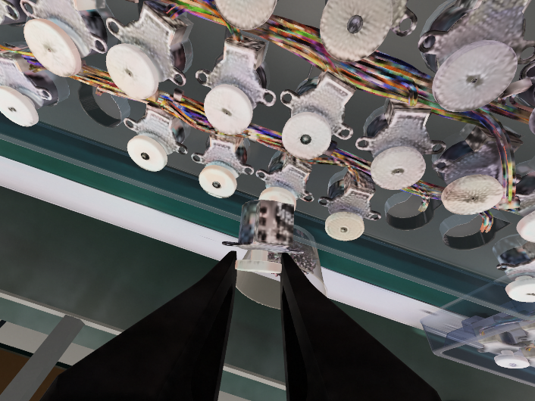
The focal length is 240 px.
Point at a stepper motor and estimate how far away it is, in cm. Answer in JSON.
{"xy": [259, 237], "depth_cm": 8.9}
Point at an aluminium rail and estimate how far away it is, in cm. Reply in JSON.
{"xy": [123, 216], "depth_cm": 23.8}
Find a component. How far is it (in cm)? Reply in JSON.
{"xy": [73, 10], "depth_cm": 9.9}
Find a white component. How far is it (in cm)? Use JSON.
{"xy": [528, 278], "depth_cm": 14.3}
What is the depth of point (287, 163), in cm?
12.7
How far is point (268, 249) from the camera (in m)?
0.11
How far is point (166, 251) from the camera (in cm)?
28.2
